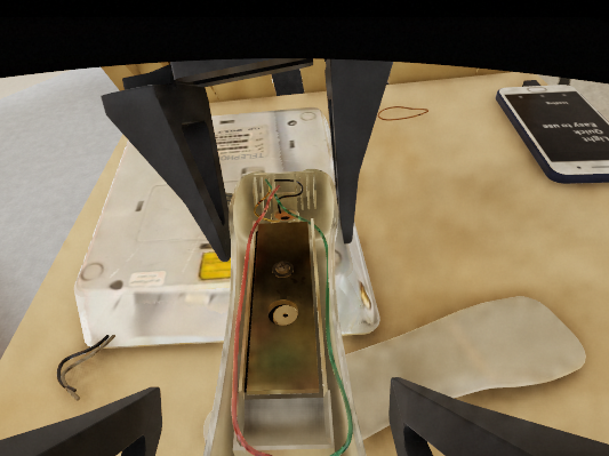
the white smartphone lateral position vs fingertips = Right by 24.6cm.
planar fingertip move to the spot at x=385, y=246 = Right by 7.4cm; up by 0.9cm.
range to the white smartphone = 36.2cm.
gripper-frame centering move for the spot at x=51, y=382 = Left by 12.9cm; down by 5.5cm.
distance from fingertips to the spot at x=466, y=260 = 19.6cm.
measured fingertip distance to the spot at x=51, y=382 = 17.2cm.
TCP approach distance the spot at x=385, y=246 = 16.7cm.
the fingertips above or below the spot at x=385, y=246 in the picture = Below.
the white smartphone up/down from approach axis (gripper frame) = Up by 9.9cm.
